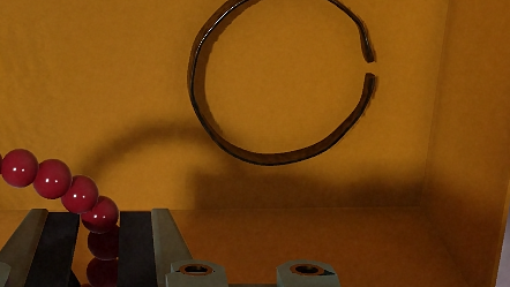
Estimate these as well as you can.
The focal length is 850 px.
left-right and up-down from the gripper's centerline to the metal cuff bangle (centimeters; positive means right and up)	[8.4, 2.1]
